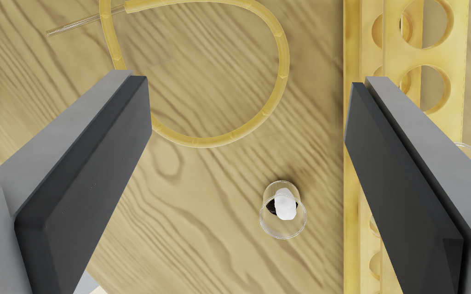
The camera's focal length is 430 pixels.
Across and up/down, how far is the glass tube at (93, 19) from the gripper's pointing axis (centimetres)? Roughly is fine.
Shift 14 centimetres left and 4 centimetres down.
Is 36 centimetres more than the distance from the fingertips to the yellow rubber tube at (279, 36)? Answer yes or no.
yes
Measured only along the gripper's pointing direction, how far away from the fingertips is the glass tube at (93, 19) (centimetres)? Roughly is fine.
The glass tube at (93, 19): 29 centimetres.
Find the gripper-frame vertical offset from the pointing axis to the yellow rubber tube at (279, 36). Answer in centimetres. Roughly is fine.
The gripper should go 5 centimetres down.
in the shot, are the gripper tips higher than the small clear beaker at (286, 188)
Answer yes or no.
Yes.
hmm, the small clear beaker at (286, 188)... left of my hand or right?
From what I can see, right.
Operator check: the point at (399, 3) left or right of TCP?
Hmm, right.
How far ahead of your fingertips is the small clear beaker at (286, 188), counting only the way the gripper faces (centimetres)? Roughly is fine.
Approximately 23 centimetres.
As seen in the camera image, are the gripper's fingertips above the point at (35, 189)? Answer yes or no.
Yes.
